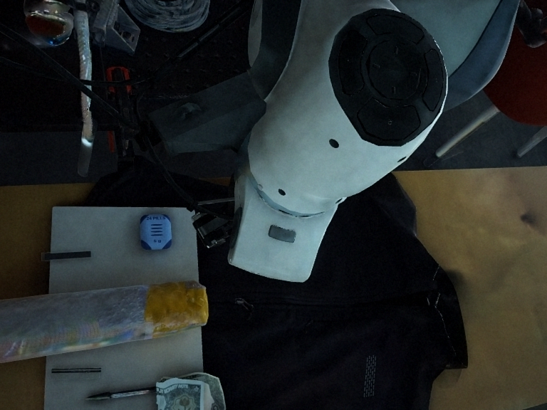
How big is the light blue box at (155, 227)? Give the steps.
Real size ≈ 5.1 cm
Edges: (155, 214), (155, 249)
Size in pixels = 249 - 214 = 35 px
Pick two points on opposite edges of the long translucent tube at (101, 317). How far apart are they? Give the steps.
Real size ≈ 7.1 cm
Edges: (98, 289), (105, 346)
Size in pixels = √((105 - 98)² + (346 - 289)²) = 57 px
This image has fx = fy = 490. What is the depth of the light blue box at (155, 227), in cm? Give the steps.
Distance = focal length × real size / size in pixels = 490 × 5.1 / 35 = 71.4 cm
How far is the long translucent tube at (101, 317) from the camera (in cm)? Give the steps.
Distance = focal length × real size / size in pixels = 490 × 7.1 / 57 = 61.0 cm
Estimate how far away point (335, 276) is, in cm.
80.2
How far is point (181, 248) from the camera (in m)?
0.719
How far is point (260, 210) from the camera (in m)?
0.360
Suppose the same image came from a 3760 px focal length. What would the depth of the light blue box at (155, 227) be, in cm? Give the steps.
Distance = focal length × real size / size in pixels = 3760 × 5.1 / 35 = 547.9 cm
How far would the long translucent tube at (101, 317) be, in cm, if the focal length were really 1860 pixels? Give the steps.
Distance = focal length × real size / size in pixels = 1860 × 7.1 / 57 = 231.7 cm
